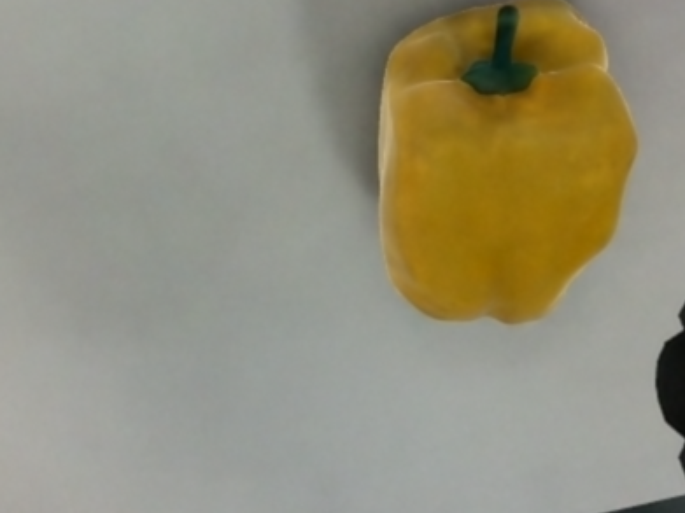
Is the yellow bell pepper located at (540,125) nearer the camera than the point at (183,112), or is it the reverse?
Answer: The yellow bell pepper located at (540,125).
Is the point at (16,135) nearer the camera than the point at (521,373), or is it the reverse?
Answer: The point at (16,135).
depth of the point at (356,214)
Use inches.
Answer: 11.8 inches.
